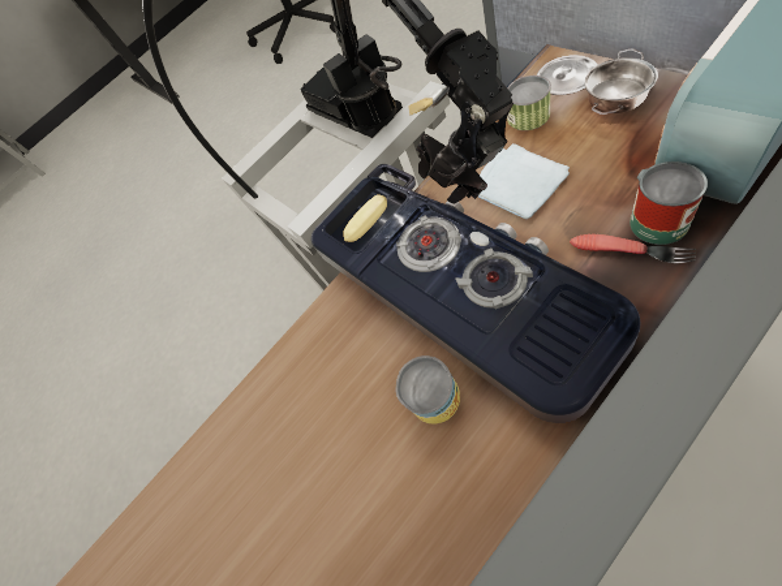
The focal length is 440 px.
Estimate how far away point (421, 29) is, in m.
0.440
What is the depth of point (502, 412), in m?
0.494
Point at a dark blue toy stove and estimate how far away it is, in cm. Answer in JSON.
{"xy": [441, 249], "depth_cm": 57.8}
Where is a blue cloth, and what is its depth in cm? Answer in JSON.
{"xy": [520, 193], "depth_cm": 62.7}
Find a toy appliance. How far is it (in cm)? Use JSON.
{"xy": [764, 46], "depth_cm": 44.2}
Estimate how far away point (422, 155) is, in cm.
54.9
